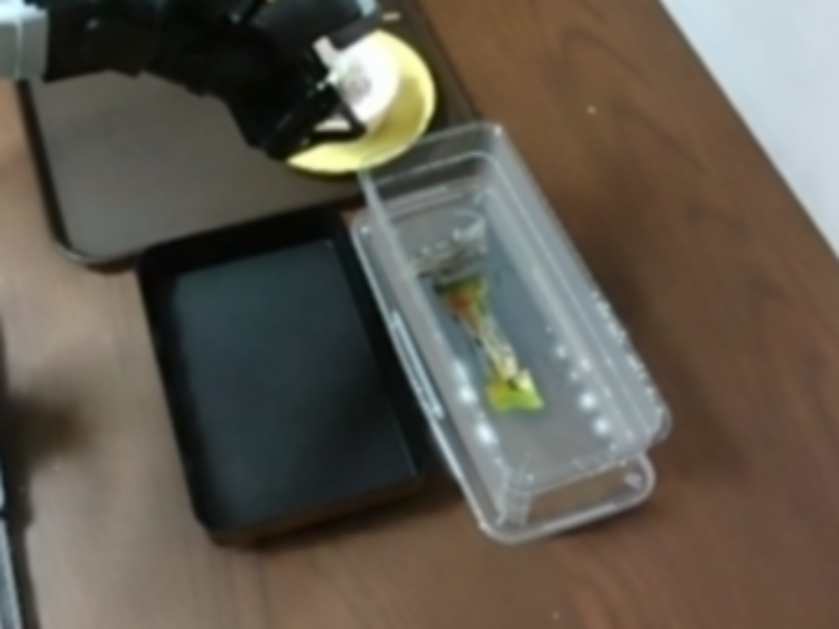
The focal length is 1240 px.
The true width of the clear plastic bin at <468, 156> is 151 millimeters.
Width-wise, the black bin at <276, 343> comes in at 186 millimeters.
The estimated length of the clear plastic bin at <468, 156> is 326 millimeters.
